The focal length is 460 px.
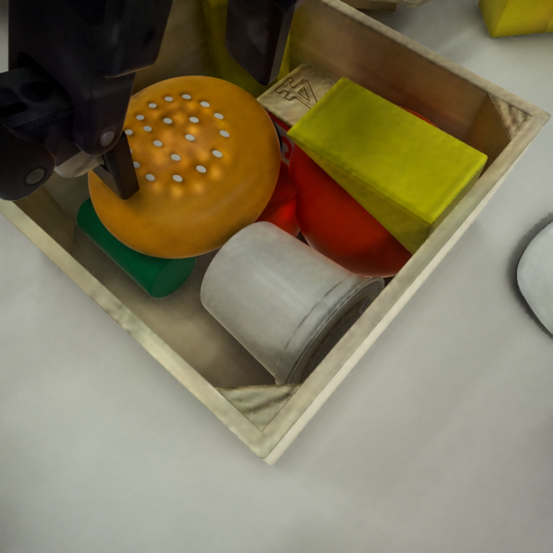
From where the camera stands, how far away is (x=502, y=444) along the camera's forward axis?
160mm

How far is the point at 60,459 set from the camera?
162 millimetres

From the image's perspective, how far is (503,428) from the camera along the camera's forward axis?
6.38 inches

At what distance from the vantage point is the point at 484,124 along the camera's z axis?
0.489 feet

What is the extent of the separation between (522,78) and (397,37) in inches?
4.34

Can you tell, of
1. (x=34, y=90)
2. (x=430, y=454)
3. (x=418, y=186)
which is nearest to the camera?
(x=34, y=90)

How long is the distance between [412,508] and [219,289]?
97 millimetres

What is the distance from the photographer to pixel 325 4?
0.535ft

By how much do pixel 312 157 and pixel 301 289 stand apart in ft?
0.14

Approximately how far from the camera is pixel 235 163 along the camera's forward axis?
14.9cm

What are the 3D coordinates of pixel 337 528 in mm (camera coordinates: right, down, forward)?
(20, 83, 151)

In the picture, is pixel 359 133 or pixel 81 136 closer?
pixel 81 136

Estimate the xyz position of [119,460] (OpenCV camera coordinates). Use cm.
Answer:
(-5.5, 6.4, 16.1)

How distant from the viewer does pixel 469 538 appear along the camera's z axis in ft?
0.49

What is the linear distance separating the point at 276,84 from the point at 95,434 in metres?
0.15

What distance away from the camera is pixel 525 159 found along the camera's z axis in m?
0.21

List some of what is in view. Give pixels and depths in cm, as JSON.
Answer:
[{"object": "long yellow block", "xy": [432, 178], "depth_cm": 13.5}]

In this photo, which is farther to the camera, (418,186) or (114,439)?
(114,439)
